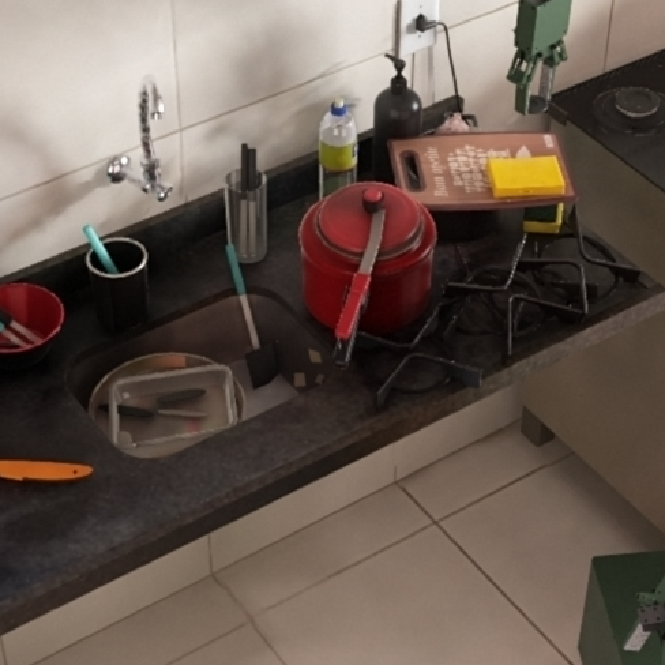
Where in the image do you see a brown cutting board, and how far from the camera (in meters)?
(462,157), 2.964 meters

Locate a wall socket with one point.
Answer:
[424,4]

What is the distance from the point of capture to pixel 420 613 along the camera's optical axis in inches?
139.11

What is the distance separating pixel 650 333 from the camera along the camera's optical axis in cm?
334.4

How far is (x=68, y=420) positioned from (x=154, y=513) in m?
0.242

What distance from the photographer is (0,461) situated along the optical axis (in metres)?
2.567

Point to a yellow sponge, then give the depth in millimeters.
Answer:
(506, 172), 2906 millimeters

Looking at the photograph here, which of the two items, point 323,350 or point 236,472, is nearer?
point 236,472

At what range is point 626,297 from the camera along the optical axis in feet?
9.448

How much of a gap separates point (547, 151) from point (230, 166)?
0.545 metres

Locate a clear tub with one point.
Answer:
(124,440)

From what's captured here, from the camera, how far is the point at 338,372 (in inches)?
107.95

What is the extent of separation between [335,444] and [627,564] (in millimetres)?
857

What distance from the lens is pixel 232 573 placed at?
3611mm

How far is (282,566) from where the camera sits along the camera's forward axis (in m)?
3.626

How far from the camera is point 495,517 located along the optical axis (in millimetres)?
3732

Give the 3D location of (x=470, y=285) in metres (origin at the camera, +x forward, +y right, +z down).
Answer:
(2.772, 0.222, -0.075)

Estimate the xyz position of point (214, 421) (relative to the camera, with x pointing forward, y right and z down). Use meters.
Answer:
(2.761, -0.189, 0.143)

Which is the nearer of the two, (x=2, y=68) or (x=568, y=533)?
(x=2, y=68)

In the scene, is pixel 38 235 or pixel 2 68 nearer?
pixel 2 68

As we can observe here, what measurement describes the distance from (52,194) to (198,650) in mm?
1122
